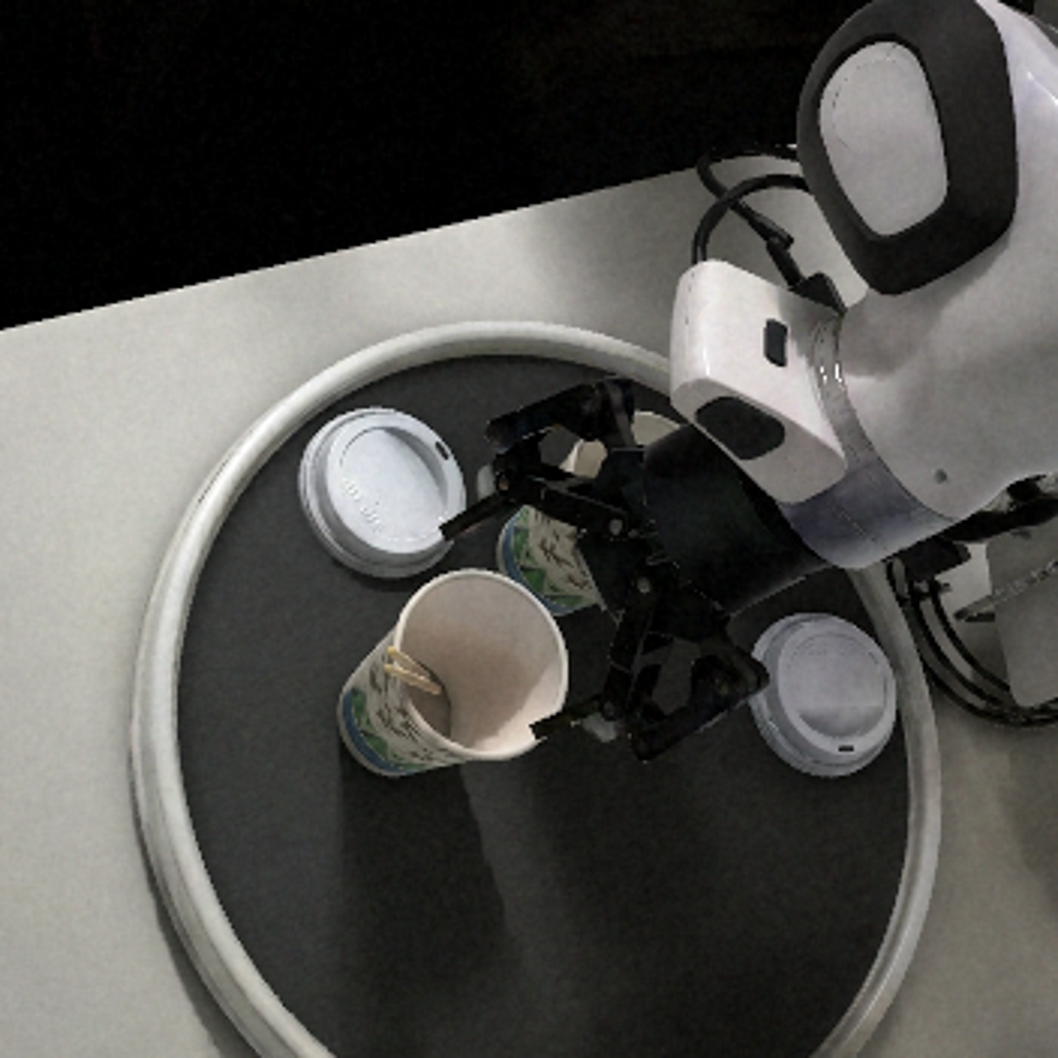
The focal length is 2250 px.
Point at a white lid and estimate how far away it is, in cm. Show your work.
Position in the image: (377, 464)
Edge pixels: (381, 408), (381, 576)
Size in pixels = 576 - 408 = 168 px
True size ~ 8.7 cm
Distance from the camera = focal length * true size / size in pixels = 2250 * 8.7 / 168 = 116.5 cm
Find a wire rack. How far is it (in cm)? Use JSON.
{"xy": [1047, 713], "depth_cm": 130.3}
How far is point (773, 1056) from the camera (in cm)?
116.8
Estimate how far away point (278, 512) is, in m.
1.14
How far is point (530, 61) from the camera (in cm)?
238.1
